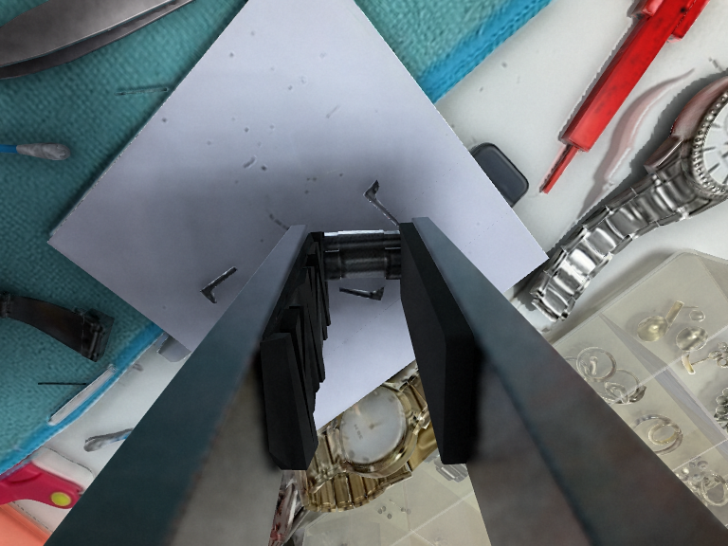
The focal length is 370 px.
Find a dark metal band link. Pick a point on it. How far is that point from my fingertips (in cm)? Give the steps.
Where the fingertips would meet: pixel (362, 264), depth: about 8.7 cm
Dark metal band link: pixel (359, 252), depth: about 8.2 cm
Ahead = object depth - fingertip depth = 8.2 - 8.7 = -0.5 cm
Right of the fingertips: about -0.1 cm
Down from the fingertips: about -0.2 cm
Distance = sqrt(ahead^2 + right^2 + down^2) = sqrt((-0.5)^2 + (-0.1)^2 + (-0.2)^2) = 0.5 cm
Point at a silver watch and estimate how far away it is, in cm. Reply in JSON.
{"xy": [700, 182], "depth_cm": 11.9}
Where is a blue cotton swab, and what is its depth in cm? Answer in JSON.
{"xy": [45, 151], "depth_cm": 11.2}
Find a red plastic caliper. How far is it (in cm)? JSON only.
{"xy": [599, 111], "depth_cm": 11.8}
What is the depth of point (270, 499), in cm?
4.1
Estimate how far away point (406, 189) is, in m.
0.117
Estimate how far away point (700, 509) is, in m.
0.021
